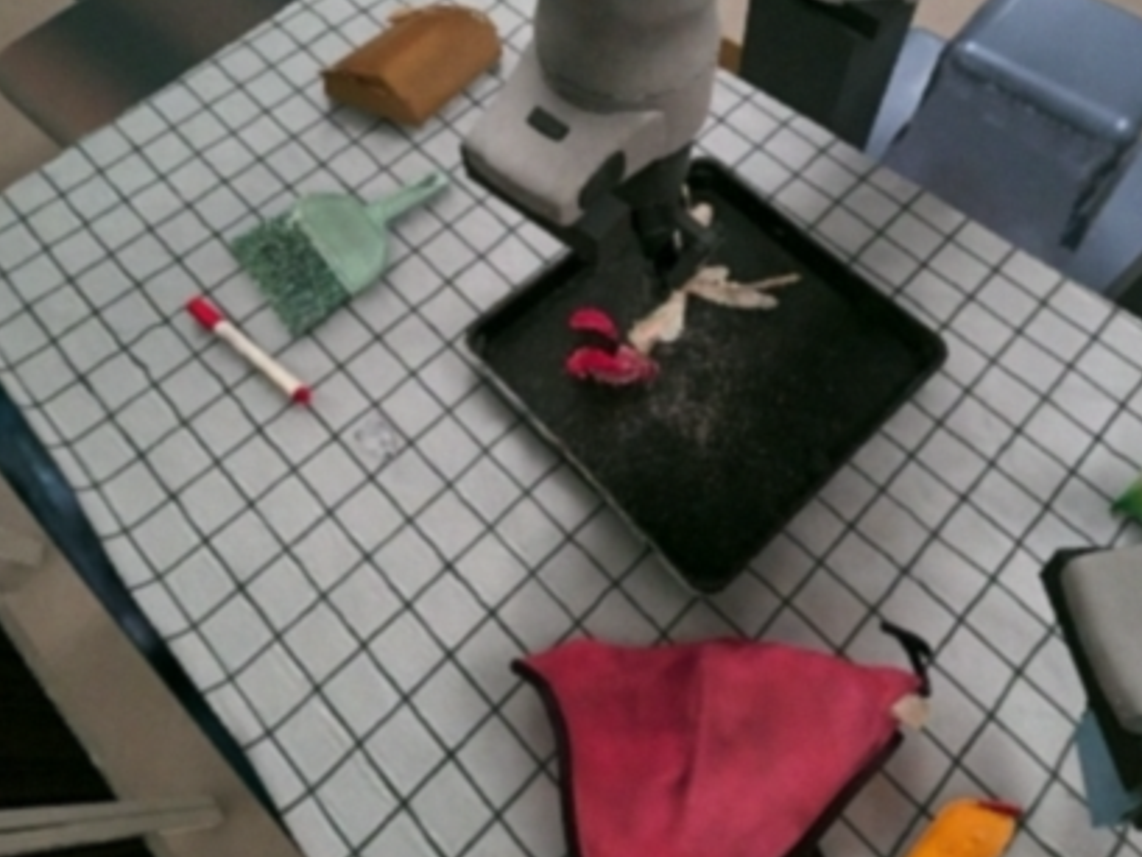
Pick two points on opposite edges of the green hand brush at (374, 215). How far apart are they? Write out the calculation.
Real size ≈ 19.0 cm
Edges: (262, 289), (443, 171)
Apparent size = √((443 - 262)² + (289 - 171)²) = 216 px
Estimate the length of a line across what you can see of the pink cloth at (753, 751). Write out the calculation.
Real size ≈ 19.8 cm
Edges: (558, 764), (901, 742)
Apparent size = √((901 - 558)² + (764 - 742)²) = 344 px
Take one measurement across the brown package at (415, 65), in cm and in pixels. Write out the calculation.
Real size ≈ 9.7 cm
Edges: (385, 28), (446, 104)
Apparent size = √((446 - 385)² + (104 - 28)²) = 97 px
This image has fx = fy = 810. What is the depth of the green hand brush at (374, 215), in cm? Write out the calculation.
Depth = focal length × real size / apparent size = 810 × 19.0 / 216 = 71.2 cm
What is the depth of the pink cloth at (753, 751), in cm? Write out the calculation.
Depth = focal length × real size / apparent size = 810 × 19.8 / 344 = 46.6 cm
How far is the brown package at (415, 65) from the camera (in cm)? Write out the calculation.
Depth = focal length × real size / apparent size = 810 × 9.7 / 97 = 81.0 cm
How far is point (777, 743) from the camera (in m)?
0.500
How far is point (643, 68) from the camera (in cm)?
34.9
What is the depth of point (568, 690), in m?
0.545
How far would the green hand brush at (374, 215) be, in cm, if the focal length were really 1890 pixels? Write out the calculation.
Depth = focal length × real size / apparent size = 1890 × 19.0 / 216 = 166.2 cm
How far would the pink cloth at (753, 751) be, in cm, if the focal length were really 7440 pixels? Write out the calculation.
Depth = focal length × real size / apparent size = 7440 × 19.8 / 344 = 428.2 cm
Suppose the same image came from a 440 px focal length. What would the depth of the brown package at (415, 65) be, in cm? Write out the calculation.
Depth = focal length × real size / apparent size = 440 × 9.7 / 97 = 44.0 cm
